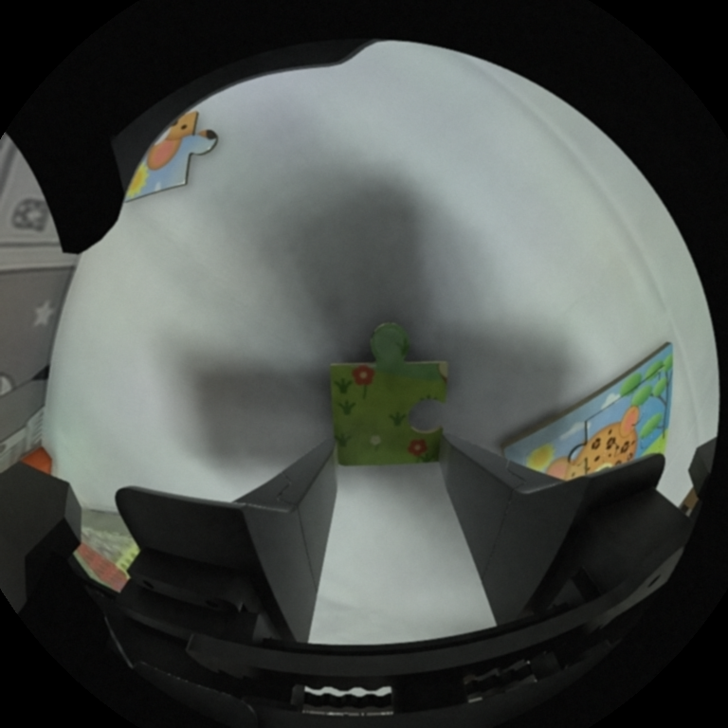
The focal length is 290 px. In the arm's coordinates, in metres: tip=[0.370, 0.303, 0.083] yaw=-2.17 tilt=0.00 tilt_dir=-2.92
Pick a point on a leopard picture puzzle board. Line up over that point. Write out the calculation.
Leopard picture puzzle board: at (553, 451)
Spot straight below the gripper: (383, 429)
Offset right in the picture ≈ 0.092 m
Offset up in the picture ≈ -0.019 m
Picture right, in the arm's axes = (cos(yaw), sin(yaw)) = (cos(-2.17), sin(-2.17)) = (-0.564, -0.826)
Picture up, in the arm's axes = (-sin(yaw), cos(yaw)) = (0.826, -0.564)
Move = offset right × picture right + offset up × picture up = 0.092 × (-0.564, -0.826) + (-0.019) × (0.826, -0.564) = (-0.068, -0.065) m
New position = tip + move = (0.370, 0.303) + (-0.068, -0.065) = (0.302, 0.238) m
Length of the move = √((-0.068)² + (-0.065)²) = 0.094 m
Lined up already (within 0.02 m)? 0.094 ≥ 0.02, so no
